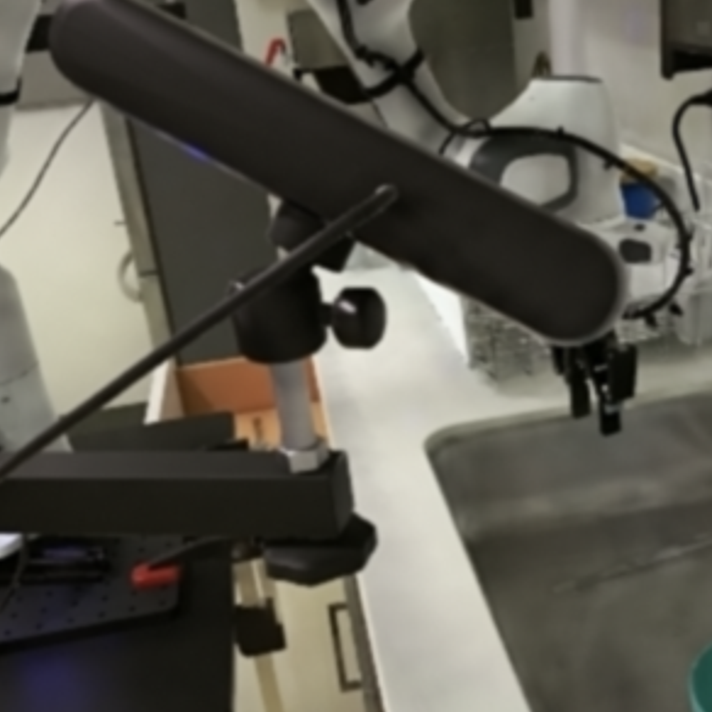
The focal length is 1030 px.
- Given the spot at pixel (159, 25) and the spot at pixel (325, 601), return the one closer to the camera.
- The spot at pixel (159, 25), it seems.
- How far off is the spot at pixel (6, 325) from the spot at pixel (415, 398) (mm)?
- 523mm
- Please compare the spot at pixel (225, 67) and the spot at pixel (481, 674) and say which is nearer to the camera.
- The spot at pixel (225, 67) is nearer the lens.
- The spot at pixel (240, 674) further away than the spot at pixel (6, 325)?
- Yes
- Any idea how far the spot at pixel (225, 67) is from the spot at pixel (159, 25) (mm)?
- approx 22mm
